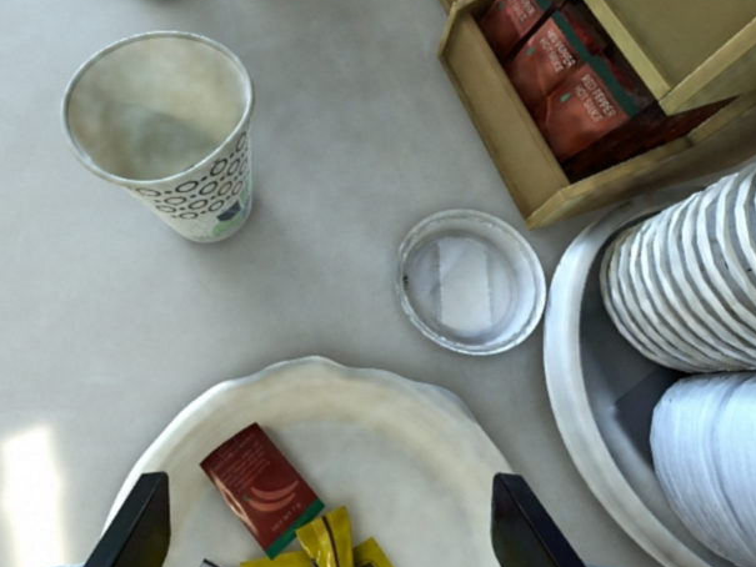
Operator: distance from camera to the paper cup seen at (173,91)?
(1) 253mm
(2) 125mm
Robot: (1) 253mm
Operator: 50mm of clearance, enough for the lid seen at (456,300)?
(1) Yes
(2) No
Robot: (2) No
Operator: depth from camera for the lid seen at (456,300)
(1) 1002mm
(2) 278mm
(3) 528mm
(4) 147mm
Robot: (2) 278mm
